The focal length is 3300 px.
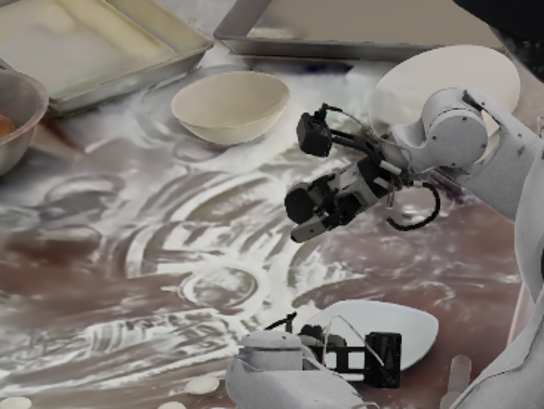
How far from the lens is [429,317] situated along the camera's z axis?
429.7cm

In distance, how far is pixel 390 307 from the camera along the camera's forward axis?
433.9 cm

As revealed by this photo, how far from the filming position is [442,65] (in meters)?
4.81

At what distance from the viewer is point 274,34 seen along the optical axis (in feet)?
16.80

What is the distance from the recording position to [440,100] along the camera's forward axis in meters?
4.22

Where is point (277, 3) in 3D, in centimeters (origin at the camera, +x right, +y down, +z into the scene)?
(0.9, -31.8, 521.8)

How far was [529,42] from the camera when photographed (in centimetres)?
365.7

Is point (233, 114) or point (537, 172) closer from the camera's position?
point (537, 172)

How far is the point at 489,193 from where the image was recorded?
4.20 metres

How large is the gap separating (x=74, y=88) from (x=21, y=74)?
0.14 metres

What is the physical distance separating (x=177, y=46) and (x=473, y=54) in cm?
51.6

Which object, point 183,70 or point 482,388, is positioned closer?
point 482,388

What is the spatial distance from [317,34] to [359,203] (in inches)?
35.79

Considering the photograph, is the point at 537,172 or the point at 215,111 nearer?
the point at 537,172

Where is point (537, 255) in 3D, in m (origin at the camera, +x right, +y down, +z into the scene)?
(0.298, 0.057, 3.716)

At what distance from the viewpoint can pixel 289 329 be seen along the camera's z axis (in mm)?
3941

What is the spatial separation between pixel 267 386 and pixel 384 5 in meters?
1.50

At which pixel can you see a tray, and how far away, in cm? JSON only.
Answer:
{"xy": [37, 34], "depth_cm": 522.5}
